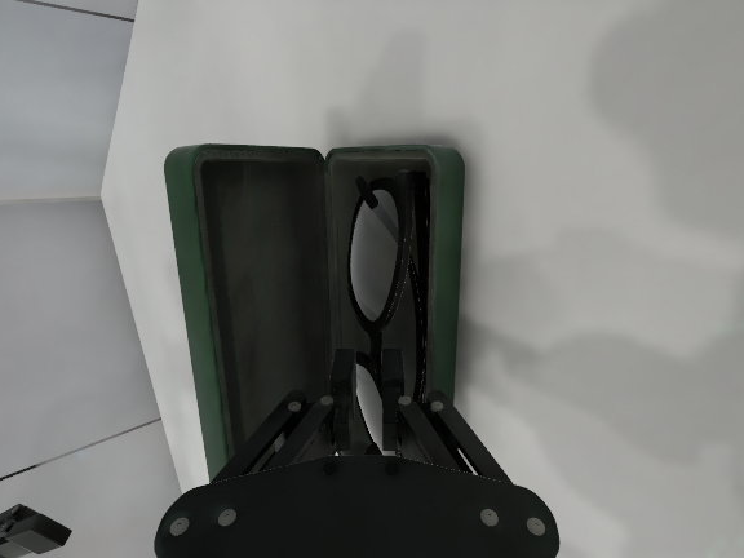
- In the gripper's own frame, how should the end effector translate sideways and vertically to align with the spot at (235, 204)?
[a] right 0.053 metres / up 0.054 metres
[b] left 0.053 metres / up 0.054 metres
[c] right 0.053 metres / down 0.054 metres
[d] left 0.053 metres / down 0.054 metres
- b
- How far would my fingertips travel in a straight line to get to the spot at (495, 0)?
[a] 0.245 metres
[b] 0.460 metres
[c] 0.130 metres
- c
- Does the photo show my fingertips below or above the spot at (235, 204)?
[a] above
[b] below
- b
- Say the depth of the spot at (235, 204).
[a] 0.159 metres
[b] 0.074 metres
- a
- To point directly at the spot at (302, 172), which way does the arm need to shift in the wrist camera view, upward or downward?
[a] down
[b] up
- b
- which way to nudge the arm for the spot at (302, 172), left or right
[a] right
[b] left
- b
